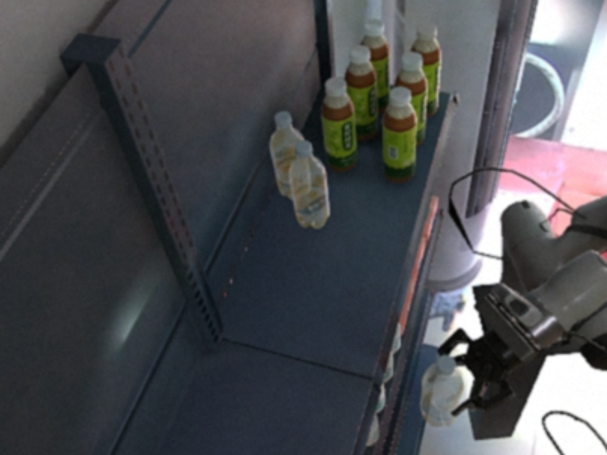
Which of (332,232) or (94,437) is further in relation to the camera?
(332,232)

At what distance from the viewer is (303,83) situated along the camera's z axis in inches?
57.90

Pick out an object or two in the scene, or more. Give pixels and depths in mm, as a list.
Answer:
- lemon soda bottle (448, 398): 1089 mm
- tea bottle (402, 143): 1274 mm

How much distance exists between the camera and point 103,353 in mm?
863

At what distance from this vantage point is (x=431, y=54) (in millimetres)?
1341

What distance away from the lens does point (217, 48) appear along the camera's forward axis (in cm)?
102.9

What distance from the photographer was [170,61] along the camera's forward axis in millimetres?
901

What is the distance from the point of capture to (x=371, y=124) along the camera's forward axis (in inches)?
55.73

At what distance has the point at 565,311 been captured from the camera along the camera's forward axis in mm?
1100

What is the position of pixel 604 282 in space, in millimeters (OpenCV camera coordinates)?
(483, 88, 1091)

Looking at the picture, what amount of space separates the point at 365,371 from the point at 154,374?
0.344 meters

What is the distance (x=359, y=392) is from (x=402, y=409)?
0.895 metres

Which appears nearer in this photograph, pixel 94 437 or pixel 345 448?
pixel 94 437

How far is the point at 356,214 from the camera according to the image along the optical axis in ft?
4.370

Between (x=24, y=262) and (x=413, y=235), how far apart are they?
0.789m

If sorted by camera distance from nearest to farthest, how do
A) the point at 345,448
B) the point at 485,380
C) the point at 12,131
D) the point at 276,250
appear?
the point at 12,131
the point at 345,448
the point at 485,380
the point at 276,250

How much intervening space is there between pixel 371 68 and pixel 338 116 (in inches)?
5.06

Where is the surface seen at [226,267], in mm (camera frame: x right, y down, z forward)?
(-142, 74, 1259)
